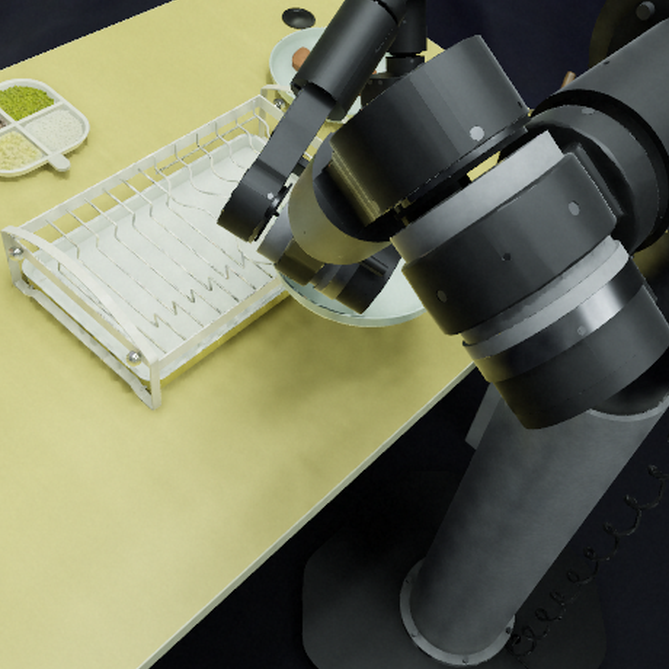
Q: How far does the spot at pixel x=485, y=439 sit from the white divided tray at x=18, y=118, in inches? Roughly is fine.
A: 30 in or so.
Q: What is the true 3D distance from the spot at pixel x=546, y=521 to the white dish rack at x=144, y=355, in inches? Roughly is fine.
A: I'd say 22 in.
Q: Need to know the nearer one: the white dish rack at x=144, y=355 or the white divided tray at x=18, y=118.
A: The white dish rack, I think.
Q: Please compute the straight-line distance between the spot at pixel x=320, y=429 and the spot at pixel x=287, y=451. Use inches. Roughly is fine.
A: Close to 2 in.
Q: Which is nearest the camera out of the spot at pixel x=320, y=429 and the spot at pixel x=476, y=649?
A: The nearer one is the spot at pixel x=320, y=429.
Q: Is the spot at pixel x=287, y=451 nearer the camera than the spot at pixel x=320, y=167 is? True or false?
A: false
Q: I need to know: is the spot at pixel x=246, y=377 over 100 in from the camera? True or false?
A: false
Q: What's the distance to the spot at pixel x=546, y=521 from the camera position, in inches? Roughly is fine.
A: About 47 in.
